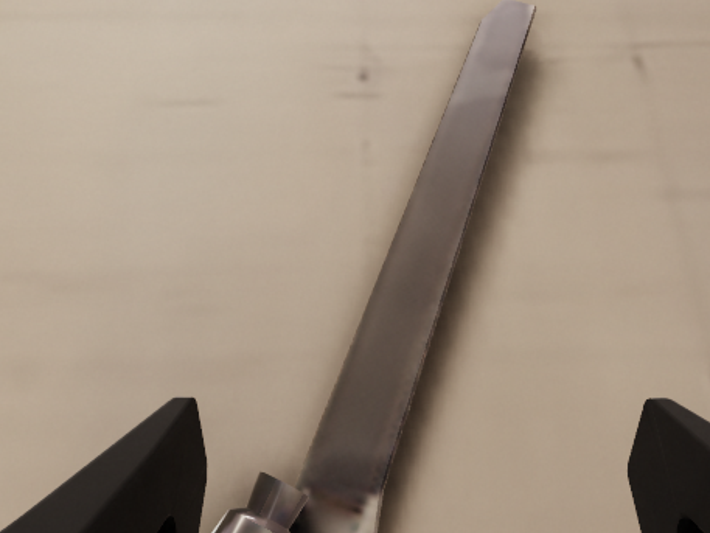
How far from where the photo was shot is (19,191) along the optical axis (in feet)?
0.70

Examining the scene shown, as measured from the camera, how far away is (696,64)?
23.4cm

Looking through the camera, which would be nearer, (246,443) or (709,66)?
(246,443)

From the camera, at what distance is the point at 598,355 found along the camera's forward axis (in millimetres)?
187

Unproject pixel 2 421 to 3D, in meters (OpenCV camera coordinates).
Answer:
(-0.094, 0.041, 0.181)

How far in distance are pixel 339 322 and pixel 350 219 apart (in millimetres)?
34

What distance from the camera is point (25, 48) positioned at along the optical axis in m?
0.24

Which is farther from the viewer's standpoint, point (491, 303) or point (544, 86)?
point (544, 86)

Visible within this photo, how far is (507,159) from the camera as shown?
0.711 ft

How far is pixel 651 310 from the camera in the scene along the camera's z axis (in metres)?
0.19

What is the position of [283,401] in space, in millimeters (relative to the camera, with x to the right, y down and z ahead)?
(-19, 37, 182)

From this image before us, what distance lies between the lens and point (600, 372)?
0.18 meters

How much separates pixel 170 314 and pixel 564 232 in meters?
0.12

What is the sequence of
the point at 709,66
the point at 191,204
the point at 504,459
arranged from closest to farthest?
the point at 504,459
the point at 191,204
the point at 709,66

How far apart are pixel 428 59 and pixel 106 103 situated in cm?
11.1

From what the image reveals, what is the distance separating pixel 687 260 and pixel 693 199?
0.02 m

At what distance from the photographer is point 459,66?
23.4 cm

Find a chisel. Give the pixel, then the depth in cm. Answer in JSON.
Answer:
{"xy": [445, 185], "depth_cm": 20.2}
